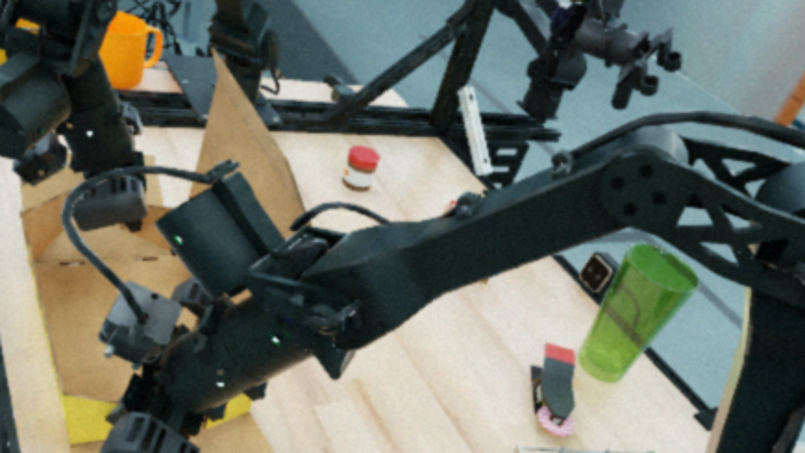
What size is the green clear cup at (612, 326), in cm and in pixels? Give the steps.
Actual size ≈ 17.1 cm
Edge pixels: (579, 366), (674, 255)
Size in pixels = sqrt((674 - 579)^2 + (366 - 255)^2) = 146 px
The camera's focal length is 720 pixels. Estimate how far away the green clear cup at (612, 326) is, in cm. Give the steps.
Distance = focal length * actual size / size in pixels = 720 * 17.1 / 146 = 84.3 cm
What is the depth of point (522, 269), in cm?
101.7
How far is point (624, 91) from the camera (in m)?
1.273
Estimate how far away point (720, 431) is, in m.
0.385
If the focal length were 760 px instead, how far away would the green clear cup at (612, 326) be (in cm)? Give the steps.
Distance = focal length * actual size / size in pixels = 760 * 17.1 / 146 = 89.0 cm
